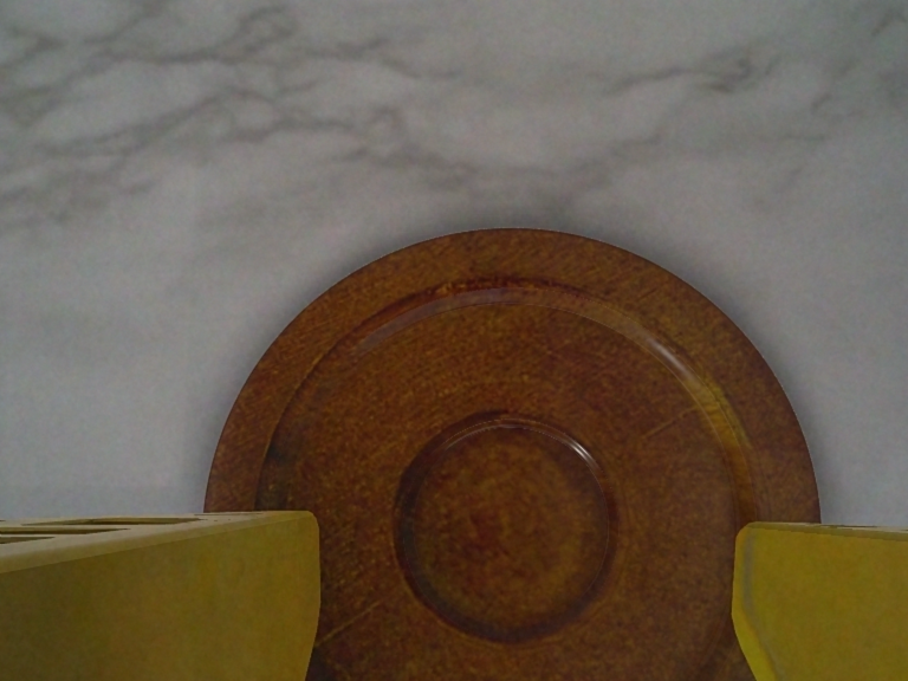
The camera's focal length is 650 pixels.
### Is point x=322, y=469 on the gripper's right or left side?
left

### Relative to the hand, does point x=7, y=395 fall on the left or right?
left

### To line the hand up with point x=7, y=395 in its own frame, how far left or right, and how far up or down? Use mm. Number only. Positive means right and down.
[-96, -10]

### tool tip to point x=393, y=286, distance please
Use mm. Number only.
55

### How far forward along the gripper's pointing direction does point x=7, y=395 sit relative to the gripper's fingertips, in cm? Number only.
4.5

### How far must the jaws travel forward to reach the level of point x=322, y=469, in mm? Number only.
34

